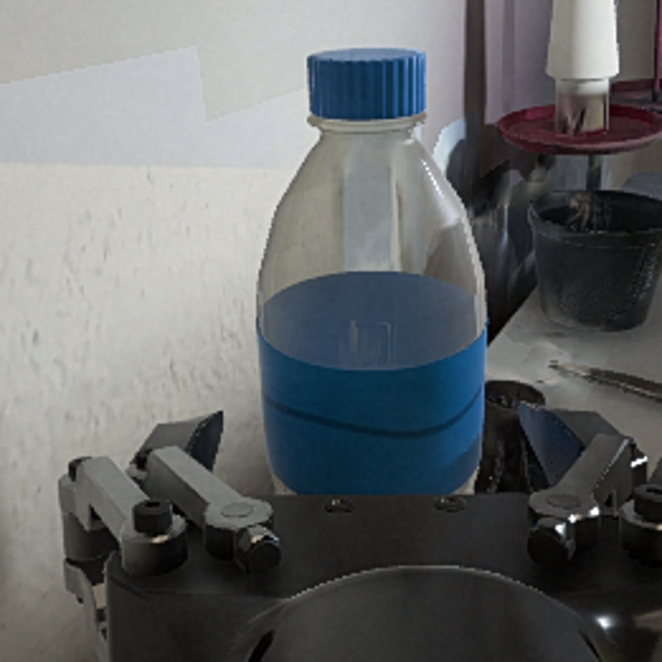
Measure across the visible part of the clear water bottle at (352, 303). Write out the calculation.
Physical size ≈ 6.0 cm
Endpoints: (256, 303), (484, 303)
Apparent size = 484 - 256 = 228 px
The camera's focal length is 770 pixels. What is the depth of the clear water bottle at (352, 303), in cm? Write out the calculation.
Depth = focal length · physical size / apparent size = 770 · 6.0 / 228 = 20.3 cm
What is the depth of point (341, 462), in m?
0.201
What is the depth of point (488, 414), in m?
0.341
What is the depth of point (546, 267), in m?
0.544
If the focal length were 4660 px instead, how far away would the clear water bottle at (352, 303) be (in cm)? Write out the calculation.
Depth = focal length · physical size / apparent size = 4660 · 6.0 / 228 = 122.6 cm
